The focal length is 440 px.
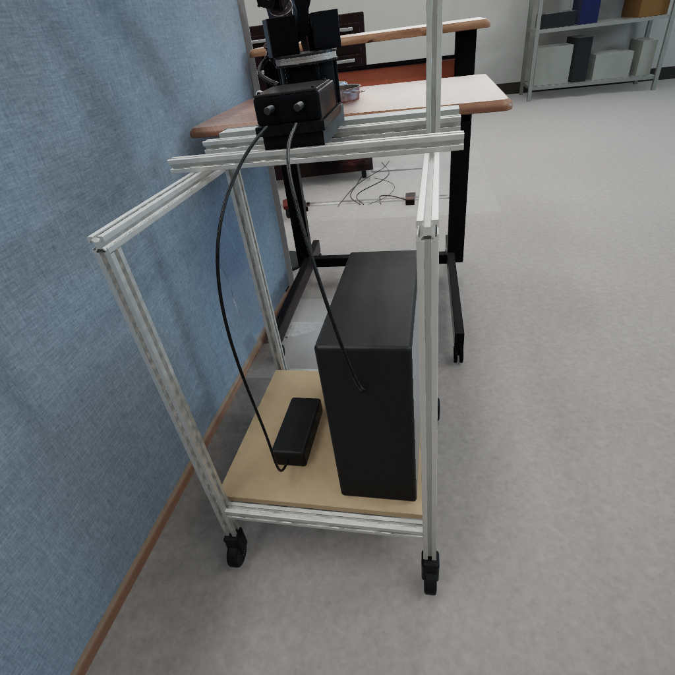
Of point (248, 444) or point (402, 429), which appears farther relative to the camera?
point (248, 444)

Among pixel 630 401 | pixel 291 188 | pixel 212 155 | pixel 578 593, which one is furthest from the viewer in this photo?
pixel 630 401

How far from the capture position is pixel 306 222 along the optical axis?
1.536 m

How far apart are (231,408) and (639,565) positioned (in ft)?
2.930

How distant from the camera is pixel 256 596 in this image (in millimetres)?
753

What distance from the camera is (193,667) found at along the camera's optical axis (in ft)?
2.226

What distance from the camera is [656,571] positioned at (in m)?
0.717

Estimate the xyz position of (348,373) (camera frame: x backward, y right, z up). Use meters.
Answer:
(-0.557, 0.014, -0.045)

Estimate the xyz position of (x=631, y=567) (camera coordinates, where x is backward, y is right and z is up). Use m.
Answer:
(-0.726, 0.482, -0.377)

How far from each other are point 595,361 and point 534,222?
0.926 meters

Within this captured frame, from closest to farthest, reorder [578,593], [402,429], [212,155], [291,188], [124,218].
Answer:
[291,188] → [124,218] → [402,429] → [212,155] → [578,593]

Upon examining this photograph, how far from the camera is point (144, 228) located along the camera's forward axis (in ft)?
1.717

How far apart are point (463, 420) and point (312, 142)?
697mm

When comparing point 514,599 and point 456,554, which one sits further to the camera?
point 456,554

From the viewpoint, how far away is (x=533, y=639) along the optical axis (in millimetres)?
659

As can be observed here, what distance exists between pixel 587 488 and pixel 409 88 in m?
0.943

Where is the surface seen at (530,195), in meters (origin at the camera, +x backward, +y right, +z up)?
(-2.118, 0.922, 0.679)

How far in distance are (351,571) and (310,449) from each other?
0.219m

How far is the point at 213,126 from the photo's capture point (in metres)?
0.905

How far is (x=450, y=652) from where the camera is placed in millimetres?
657

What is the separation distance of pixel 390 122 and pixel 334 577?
0.757 m

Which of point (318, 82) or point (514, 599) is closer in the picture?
point (318, 82)

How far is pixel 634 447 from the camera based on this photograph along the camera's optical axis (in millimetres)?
912
